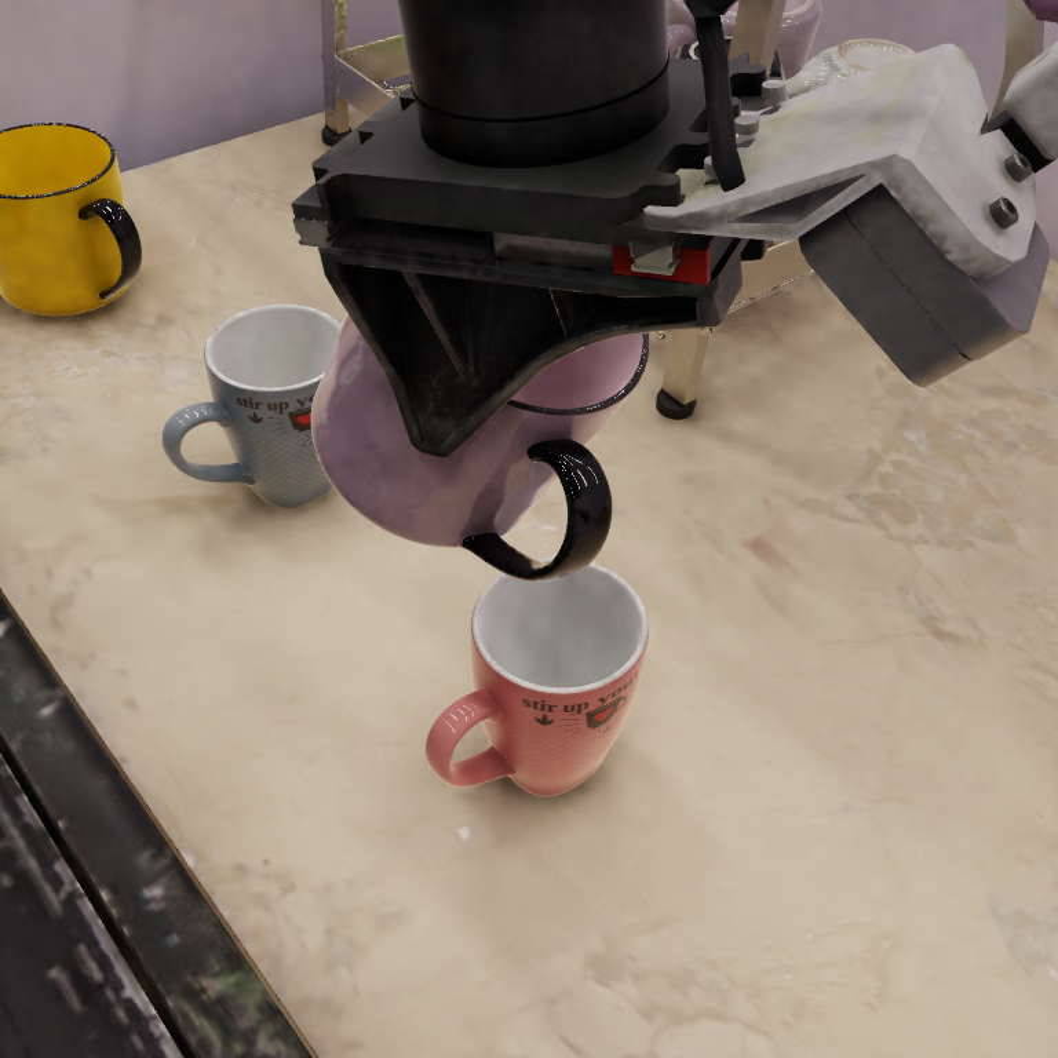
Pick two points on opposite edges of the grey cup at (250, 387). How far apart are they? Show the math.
Physical size ≈ 9.0 cm
Edges: (246, 484), (255, 307)
Size in the image = √((255 - 246)² + (484 - 307)²) = 177 px
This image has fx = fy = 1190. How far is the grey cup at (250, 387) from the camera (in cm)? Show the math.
Depth = focal length · physical size / size in the image = 1190 · 9.0 / 177 = 60.5 cm
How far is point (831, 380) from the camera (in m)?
0.732
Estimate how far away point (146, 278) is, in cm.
77.2
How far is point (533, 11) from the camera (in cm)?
23.0
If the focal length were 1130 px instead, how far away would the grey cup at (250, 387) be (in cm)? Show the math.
Depth = focal length · physical size / size in the image = 1130 · 9.0 / 177 = 57.5 cm
